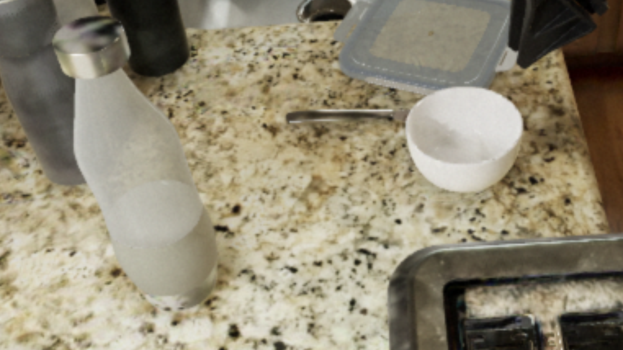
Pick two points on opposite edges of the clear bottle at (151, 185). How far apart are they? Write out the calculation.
Physical size ≈ 7.2 cm
Endpoints: (99, 206), (190, 171)
Size in the image = √((190 - 99)² + (206 - 171)²) = 97 px
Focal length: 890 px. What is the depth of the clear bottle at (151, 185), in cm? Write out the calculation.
Depth = focal length · physical size / size in the image = 890 · 7.2 / 97 = 66.1 cm
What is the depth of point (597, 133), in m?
2.175
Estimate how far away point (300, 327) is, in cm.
74.8
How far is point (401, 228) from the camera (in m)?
0.815
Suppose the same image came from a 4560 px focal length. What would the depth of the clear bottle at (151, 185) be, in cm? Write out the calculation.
Depth = focal length · physical size / size in the image = 4560 · 7.2 / 97 = 338.5 cm
